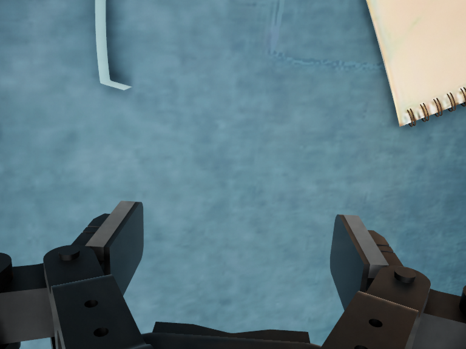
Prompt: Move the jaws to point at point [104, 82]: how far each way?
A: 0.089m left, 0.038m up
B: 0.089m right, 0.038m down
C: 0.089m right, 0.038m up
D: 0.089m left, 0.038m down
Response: A

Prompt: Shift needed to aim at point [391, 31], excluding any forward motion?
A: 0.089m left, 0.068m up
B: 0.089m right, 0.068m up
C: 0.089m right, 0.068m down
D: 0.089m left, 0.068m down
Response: B

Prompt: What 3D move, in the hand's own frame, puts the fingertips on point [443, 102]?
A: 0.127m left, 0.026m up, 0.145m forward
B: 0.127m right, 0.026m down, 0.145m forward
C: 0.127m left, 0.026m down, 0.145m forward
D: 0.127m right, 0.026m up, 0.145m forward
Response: D

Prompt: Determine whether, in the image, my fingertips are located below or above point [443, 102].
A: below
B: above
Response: A

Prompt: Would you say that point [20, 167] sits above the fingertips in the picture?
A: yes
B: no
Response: A

